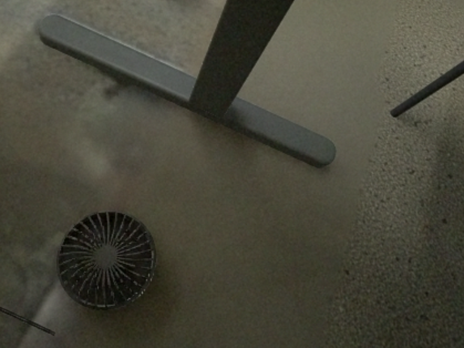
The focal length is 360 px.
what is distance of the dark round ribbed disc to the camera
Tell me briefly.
The dark round ribbed disc is at a depth of 0.563 m.

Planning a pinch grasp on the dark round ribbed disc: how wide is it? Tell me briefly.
The width across the dark round ribbed disc works out to 0.157 m.

